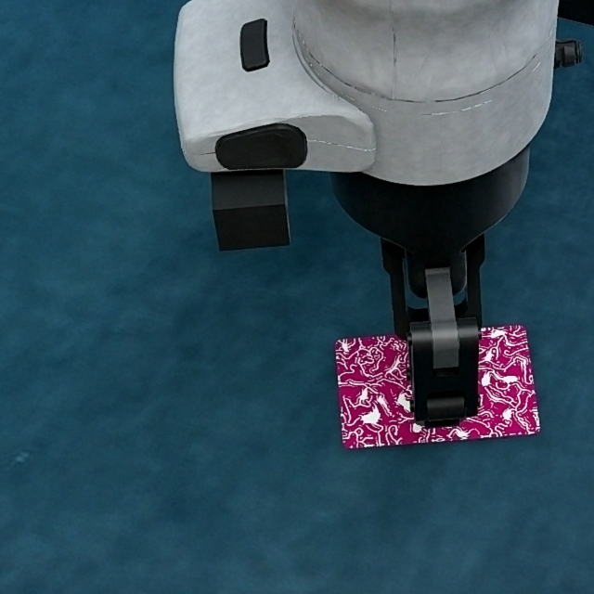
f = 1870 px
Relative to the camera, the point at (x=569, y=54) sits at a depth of 0.646 metres.
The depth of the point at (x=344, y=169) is 0.637 metres.
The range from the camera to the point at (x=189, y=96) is 0.638 metres.
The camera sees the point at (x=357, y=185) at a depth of 0.665 metres.
